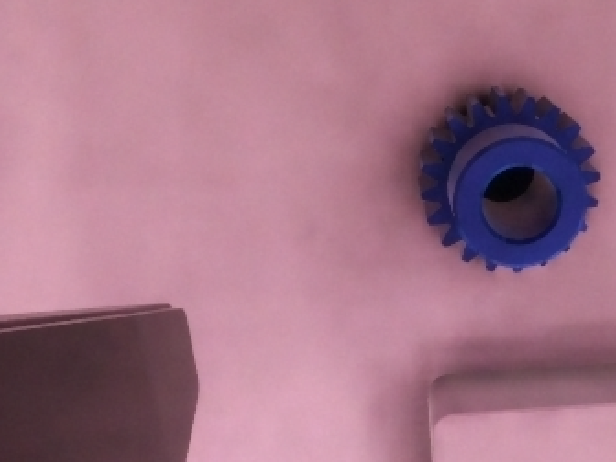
farther item, pixel (583, 303) vs pixel (479, 233): Pixel (583, 303)
deeper object, pixel (563, 164) vs pixel (211, 142): Pixel (211, 142)
measured depth of the small blue gear at (561, 165): 0.120 m
pixel (140, 26) distance from viewpoint: 0.140 m
pixel (615, 385) camera range: 0.139 m
pixel (565, 138) z-depth: 0.129 m
